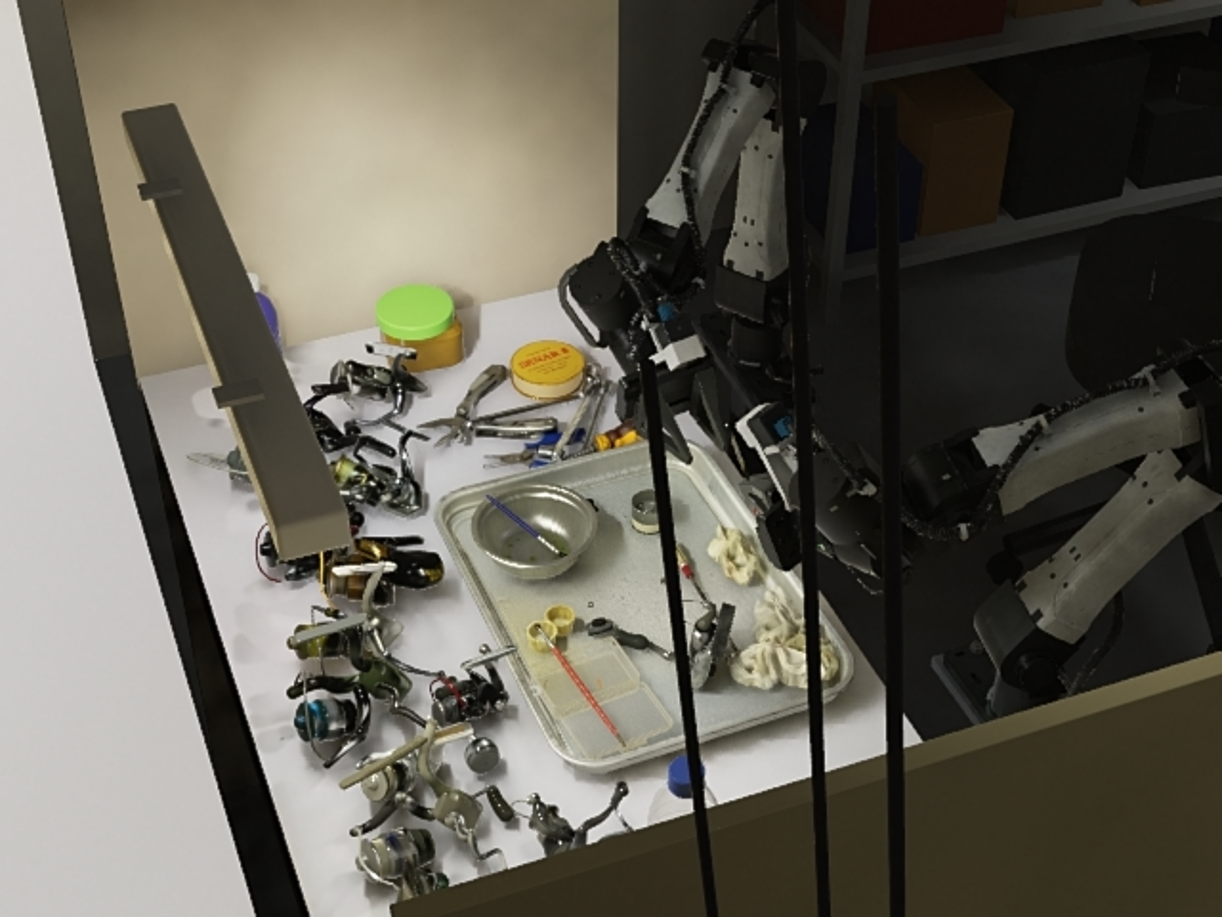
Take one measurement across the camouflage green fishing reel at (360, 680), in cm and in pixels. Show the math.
True size ≈ 10.0 cm
Edges: (298, 706), (395, 666)
Size in pixels = √((395 − 298)² + (706 − 666)²) = 105 px
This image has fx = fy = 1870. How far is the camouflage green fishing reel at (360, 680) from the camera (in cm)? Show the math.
Distance = focal length × true size ÷ size in pixels = 1870 × 10.0 ÷ 105 = 178.1 cm
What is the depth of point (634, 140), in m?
3.667
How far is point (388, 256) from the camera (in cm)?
228.2
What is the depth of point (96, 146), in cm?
205.4
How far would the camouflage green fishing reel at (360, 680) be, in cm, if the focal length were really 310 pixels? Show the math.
Distance = focal length × true size ÷ size in pixels = 310 × 10.0 ÷ 105 = 29.5 cm
